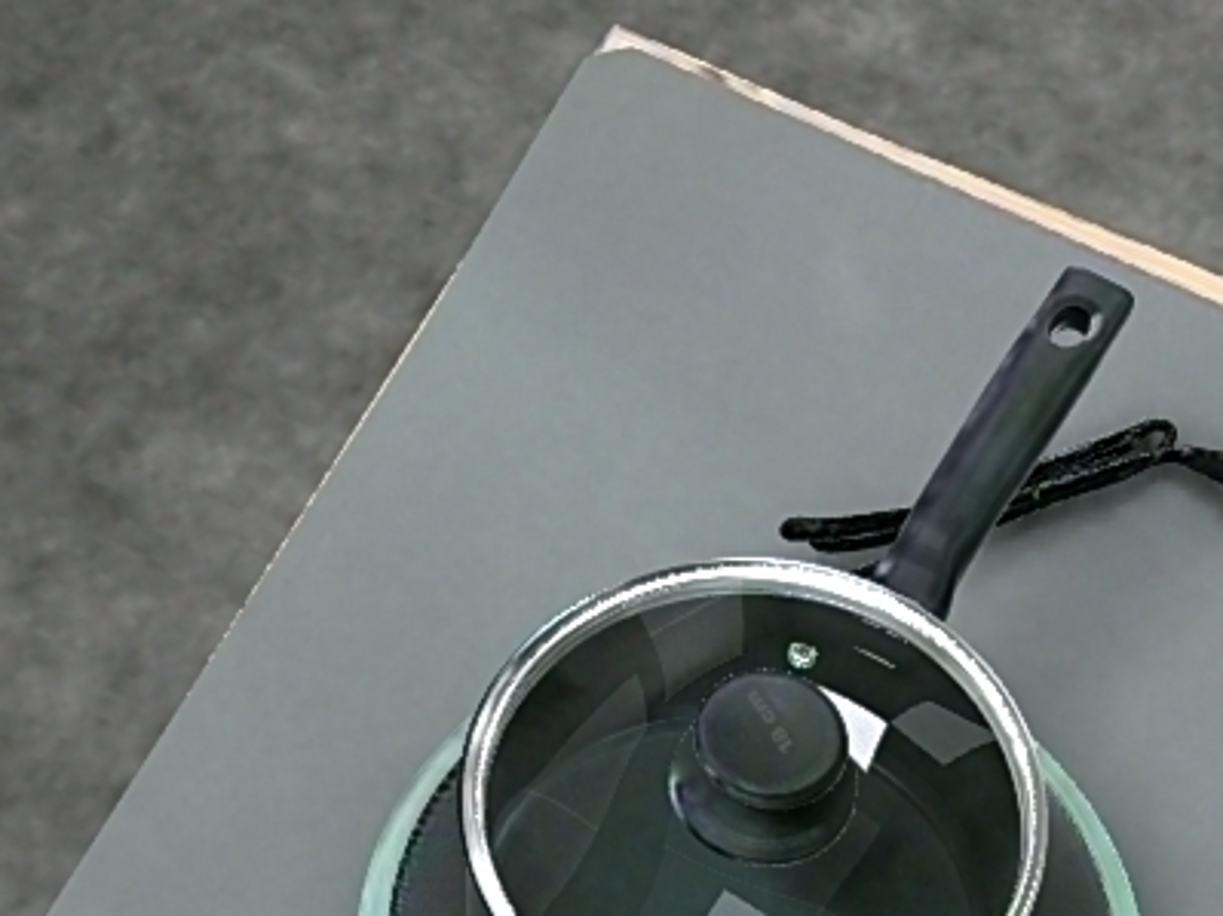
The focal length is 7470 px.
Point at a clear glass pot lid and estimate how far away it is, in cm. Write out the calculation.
Pixel: (648, 758)
Edges: (463, 811), (1047, 811)
Apparent size = 1047 - 463 = 584 px
Real size ≈ 19.2 cm
Distance = focal length × real size / apparent size = 7470 × 19.2 / 584 = 245.6 cm
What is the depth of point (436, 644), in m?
2.660
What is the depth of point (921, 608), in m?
2.499
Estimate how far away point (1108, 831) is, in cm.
264.9
